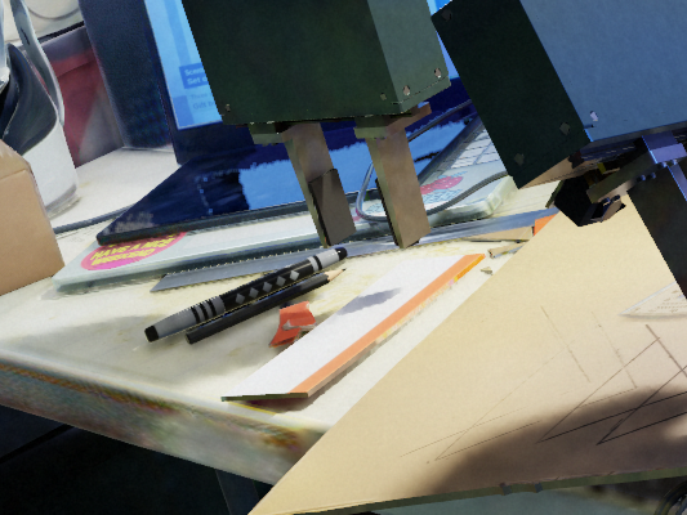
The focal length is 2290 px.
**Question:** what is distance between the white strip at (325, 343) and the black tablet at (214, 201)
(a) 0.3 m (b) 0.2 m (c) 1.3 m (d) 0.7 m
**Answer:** (a) 0.3 m

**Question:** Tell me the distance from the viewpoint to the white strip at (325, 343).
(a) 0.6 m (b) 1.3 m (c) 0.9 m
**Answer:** (b) 1.3 m

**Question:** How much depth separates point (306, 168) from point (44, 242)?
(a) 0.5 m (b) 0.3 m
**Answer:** (b) 0.3 m

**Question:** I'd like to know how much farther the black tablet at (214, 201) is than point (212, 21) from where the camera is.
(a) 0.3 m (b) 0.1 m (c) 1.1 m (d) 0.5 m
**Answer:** (a) 0.3 m

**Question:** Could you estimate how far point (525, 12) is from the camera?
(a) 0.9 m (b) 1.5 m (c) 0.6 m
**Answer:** (a) 0.9 m

